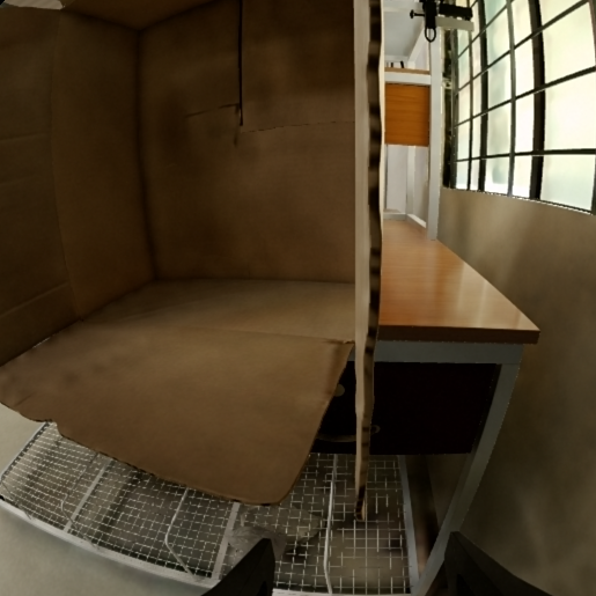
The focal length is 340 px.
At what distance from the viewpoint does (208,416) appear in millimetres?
198

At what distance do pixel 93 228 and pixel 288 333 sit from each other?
0.328 m

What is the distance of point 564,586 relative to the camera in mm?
220

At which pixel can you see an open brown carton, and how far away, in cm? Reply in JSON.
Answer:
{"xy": [134, 118], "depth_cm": 45.2}

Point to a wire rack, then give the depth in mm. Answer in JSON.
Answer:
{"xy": [78, 542], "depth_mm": 758}

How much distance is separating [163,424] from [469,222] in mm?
874

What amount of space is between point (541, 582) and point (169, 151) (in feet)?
2.847

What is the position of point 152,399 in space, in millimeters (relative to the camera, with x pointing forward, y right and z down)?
(216, -105, 67)

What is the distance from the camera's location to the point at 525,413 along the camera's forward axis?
1.494ft

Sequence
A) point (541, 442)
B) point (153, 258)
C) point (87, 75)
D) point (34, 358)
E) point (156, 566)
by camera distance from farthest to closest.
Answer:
point (156, 566) > point (153, 258) > point (541, 442) > point (87, 75) > point (34, 358)

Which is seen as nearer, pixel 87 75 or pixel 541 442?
pixel 87 75

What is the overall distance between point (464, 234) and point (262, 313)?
73.0 cm

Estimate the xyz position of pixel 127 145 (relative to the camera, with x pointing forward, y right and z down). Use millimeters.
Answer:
(451, -268, -244)

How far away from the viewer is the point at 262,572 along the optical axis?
0.075m

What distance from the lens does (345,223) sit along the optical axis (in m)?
0.420

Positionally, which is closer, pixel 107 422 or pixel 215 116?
pixel 107 422

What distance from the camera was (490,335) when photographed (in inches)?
12.23

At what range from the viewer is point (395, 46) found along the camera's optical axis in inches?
35.42

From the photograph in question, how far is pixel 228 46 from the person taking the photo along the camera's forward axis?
1.246 ft
